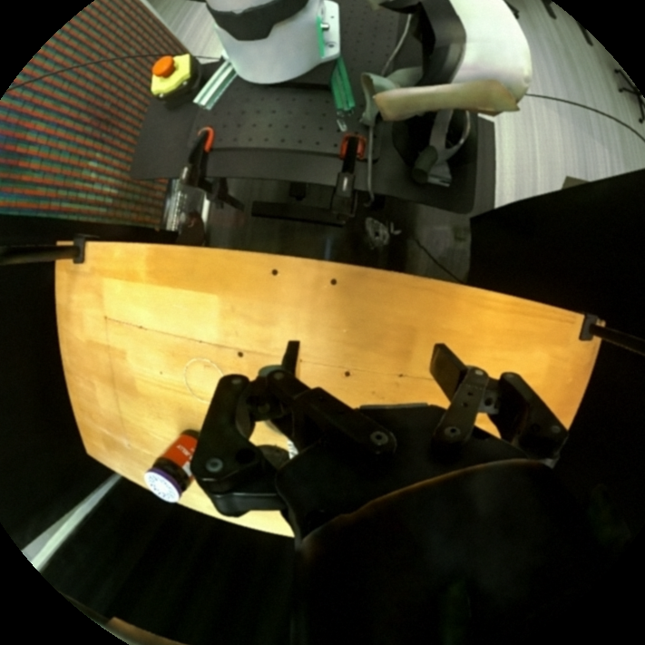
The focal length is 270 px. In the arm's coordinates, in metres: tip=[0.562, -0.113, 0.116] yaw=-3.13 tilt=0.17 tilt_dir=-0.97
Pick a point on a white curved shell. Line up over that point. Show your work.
White curved shell: pixel (477, 73)
Going straight down, the gripper lands at: (354, 306)
Error right in the picture ≈ 0.093 m
Error up in the picture ≈ 0.234 m
Picture right, in the arm's axes = (cos(yaw), sin(yaw)) = (cos(-3.13), sin(-3.13)) = (-1.000, -0.012)
Picture up, in the arm's axes = (-sin(yaw), cos(yaw)) = (0.012, -1.000)
Move = error right × picture right + error up × picture up = 0.093 × (-1.000, -0.012) + 0.234 × (0.012, -1.000) = (-0.090, -0.235) m
Goal = tip + move = (0.562, -0.113) + (-0.090, -0.235) = (0.472, -0.348) m
Length of the move = √((-0.090)² + (-0.235)²) = 0.252 m
Lined up to begin with (within 0.02 m)? 0.252 ≥ 0.02, so no
